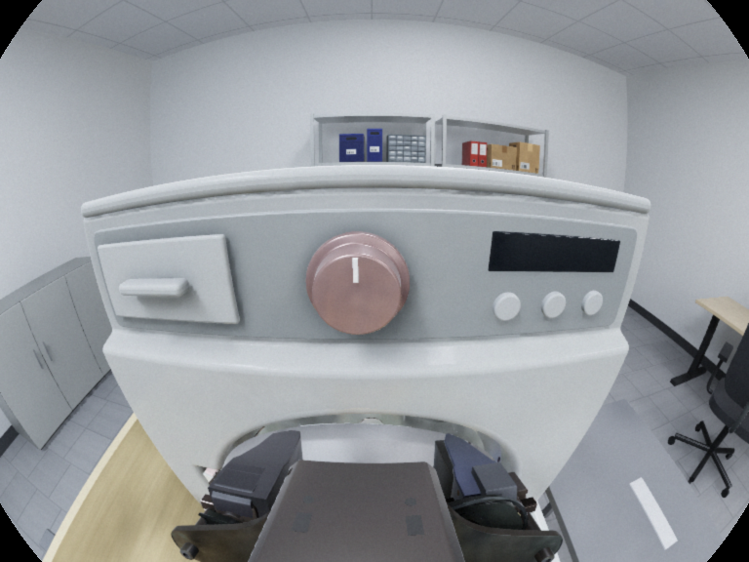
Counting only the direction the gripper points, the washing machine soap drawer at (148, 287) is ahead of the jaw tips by 1.8cm.
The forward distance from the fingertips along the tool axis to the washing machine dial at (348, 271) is 1.3cm.
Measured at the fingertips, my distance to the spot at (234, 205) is 12.7cm.
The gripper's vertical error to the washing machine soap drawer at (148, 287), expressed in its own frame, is 6.6cm up.
